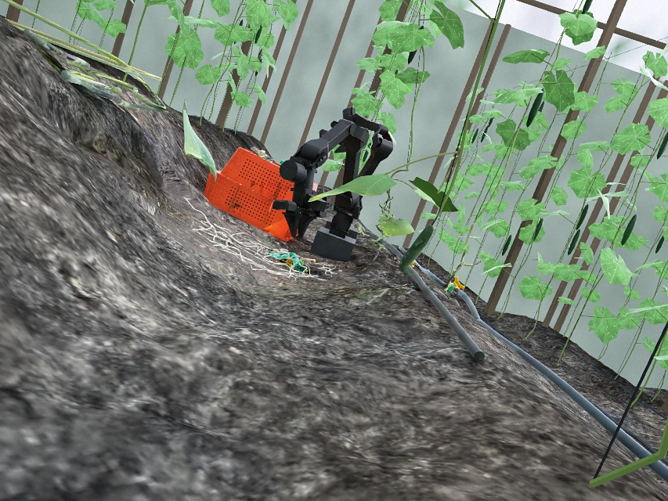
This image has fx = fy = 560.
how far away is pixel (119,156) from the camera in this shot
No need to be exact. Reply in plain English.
The z-distance from the camera to pixel (119,156) is 139 centimeters.
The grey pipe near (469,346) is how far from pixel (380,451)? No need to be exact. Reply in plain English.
The actual distance between pixel (380,451) and the grey pipe near (469,346) is close to 38 centimeters.
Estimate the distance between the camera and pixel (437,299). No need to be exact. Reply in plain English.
In camera coordinates, pixel (437,299) has a depth of 133 centimeters.
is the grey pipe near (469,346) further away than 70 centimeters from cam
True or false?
True.
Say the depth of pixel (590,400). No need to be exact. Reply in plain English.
The distance from the camera to pixel (590,400) comes out to 267 centimeters.
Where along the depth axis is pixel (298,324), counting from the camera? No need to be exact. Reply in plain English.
The distance from the camera to pixel (298,324) is 107 centimeters.
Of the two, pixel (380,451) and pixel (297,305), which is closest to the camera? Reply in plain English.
In this photo, of pixel (380,451) and pixel (297,305), the one closer to the camera is pixel (380,451).
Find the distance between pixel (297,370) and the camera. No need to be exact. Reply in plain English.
The depth of pixel (297,370) is 80 centimeters.
